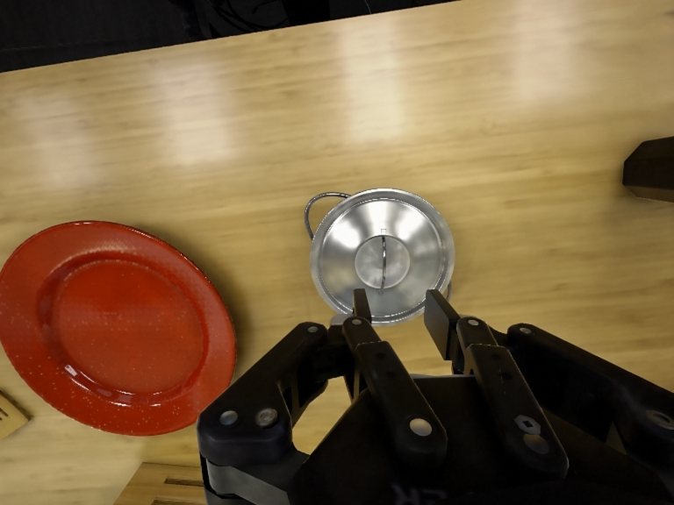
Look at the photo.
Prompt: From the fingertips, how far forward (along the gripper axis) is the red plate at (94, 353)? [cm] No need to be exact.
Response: 13

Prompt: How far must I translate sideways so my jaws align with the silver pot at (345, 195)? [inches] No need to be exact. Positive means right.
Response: -1

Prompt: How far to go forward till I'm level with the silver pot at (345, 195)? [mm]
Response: 91

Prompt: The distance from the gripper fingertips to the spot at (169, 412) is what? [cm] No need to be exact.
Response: 32

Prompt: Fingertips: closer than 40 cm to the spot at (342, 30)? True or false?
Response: true

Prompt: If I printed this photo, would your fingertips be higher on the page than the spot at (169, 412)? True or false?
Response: true

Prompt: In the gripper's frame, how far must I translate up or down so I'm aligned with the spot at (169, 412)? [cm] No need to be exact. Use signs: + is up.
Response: -20

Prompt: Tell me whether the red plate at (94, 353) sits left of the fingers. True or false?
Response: true

